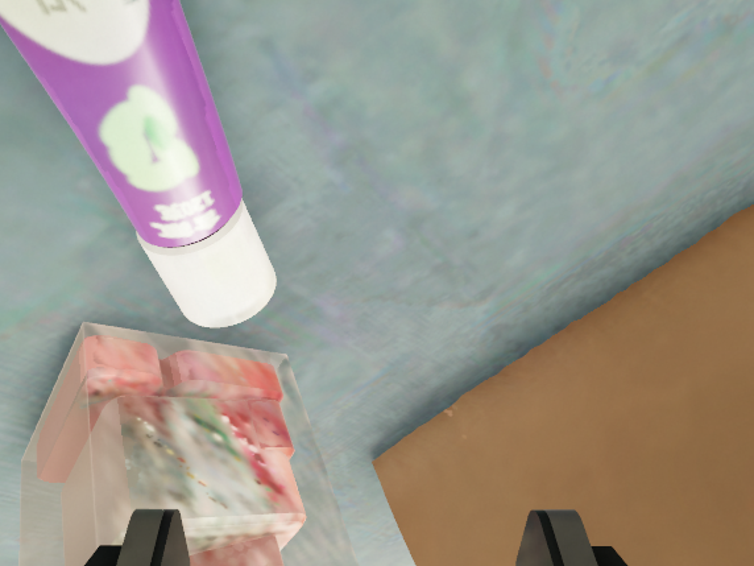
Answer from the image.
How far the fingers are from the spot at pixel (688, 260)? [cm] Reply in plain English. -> roughly 26.4 cm
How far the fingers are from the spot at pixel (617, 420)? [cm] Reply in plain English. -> roughly 22.2 cm
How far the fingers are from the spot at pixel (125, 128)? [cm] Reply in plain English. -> roughly 11.0 cm
